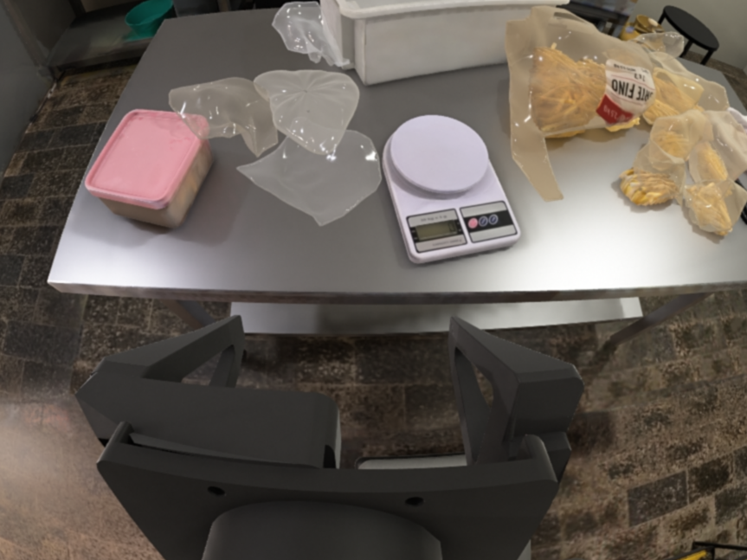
> Along the approach vector, what's the offset from the TCP to the point at (264, 215) in centimetres?
37.8 cm
> Give the lateral move that would center the gripper on the point at (420, 273). In centimetres, please.
7.2 cm right
> Project the fingertip-to-white digital kitchen scale at (434, 188) vector onto the approach axis: how long is it in centimetres?
37.8 cm
> Is the gripper pointing at the white digital kitchen scale at (434, 188) tightly enough, meaning within 4.4 cm?
No
> At what distance from the camera does the point at (249, 276) appear in centimetres?
51.4 cm
> Find the distance between the point at (420, 273) and the camera. In centimetres, please.
52.6 cm
> Need to know: does aligning with the point at (249, 276) require a leftward move of the jaws?
Yes
